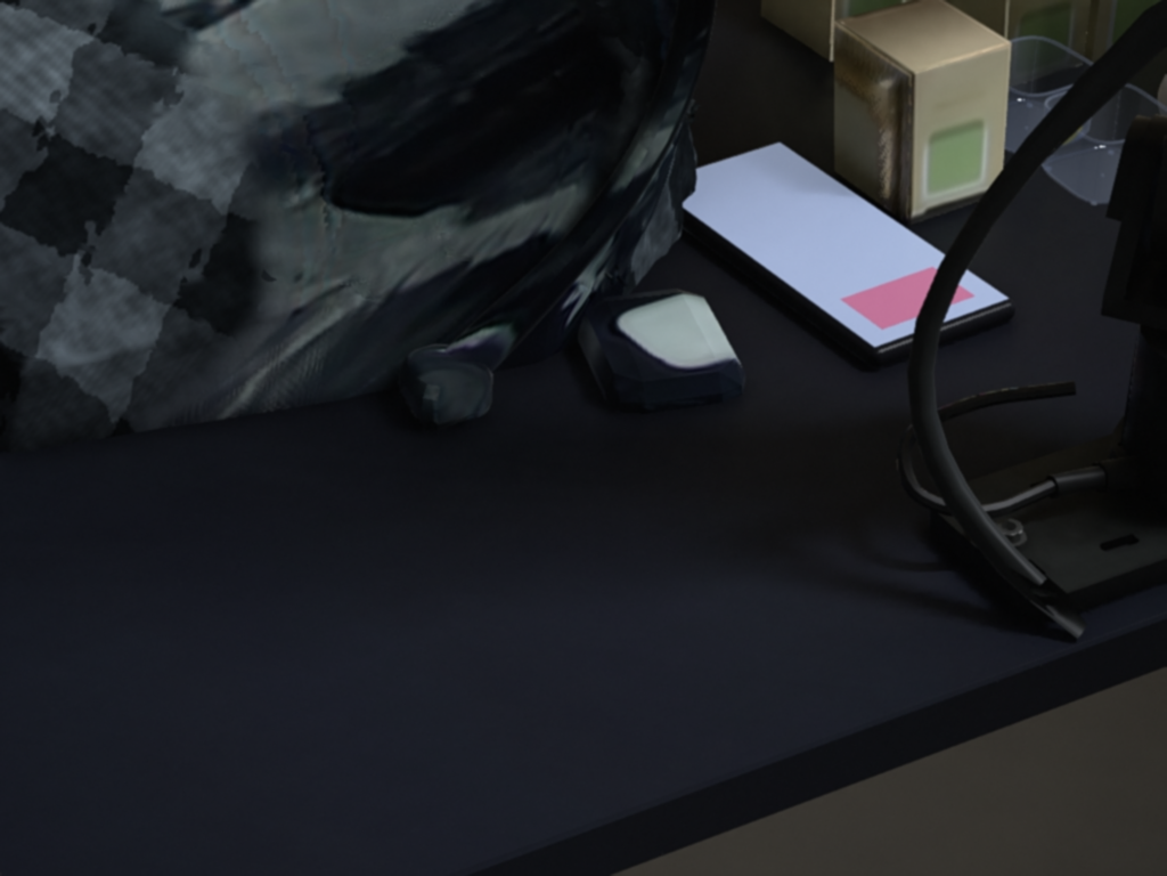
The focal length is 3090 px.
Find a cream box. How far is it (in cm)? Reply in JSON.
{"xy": [894, 146], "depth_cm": 125.0}
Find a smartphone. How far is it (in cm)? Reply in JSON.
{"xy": [838, 243], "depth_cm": 122.6}
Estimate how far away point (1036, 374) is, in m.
1.166
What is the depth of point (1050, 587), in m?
1.034
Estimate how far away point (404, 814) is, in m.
0.950
